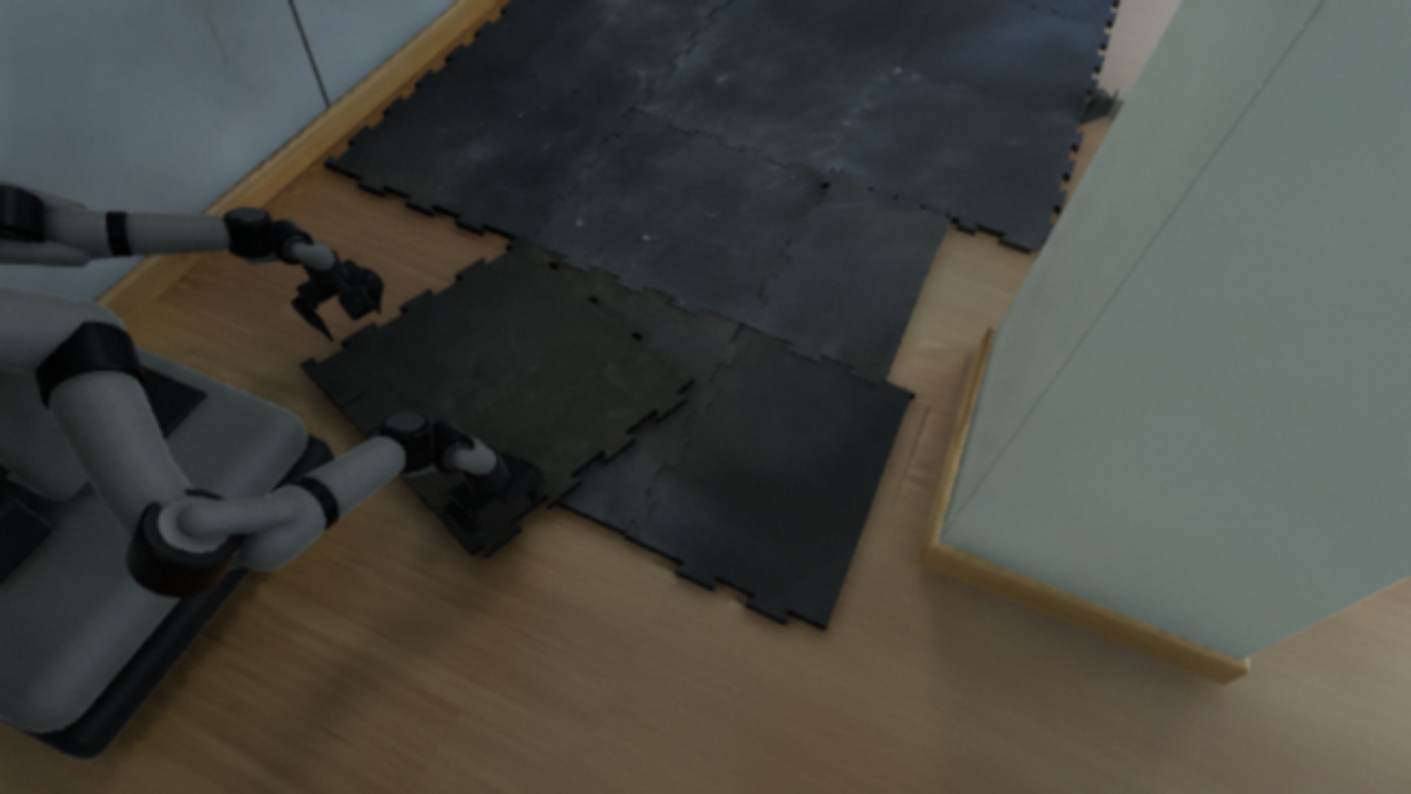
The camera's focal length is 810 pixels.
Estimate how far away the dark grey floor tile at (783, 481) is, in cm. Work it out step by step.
Physical size ≈ 32.0 cm
Endpoints: (688, 443), (868, 516)
Size in pixels = sqrt((868 - 688)^2 + (516 - 443)^2) = 194 px
Depth = focal length * physical size / size in pixels = 810 * 32.0 / 194 = 133.6 cm
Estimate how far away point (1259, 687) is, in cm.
121.3
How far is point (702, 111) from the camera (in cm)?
189.0
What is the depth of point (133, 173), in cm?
137.7
